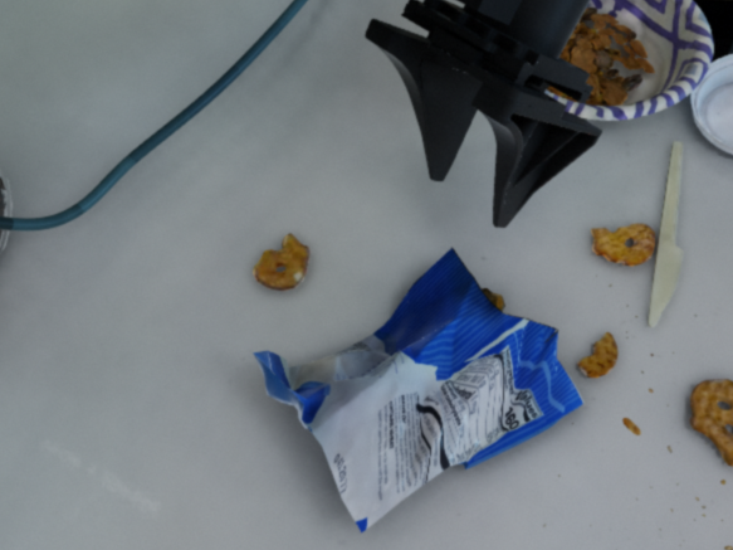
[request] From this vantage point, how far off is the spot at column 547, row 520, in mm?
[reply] 439 mm.
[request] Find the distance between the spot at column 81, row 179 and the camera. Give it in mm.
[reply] 603 mm.
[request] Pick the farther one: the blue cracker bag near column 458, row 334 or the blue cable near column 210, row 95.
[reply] The blue cable.
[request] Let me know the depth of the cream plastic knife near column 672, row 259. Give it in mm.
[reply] 506 mm.
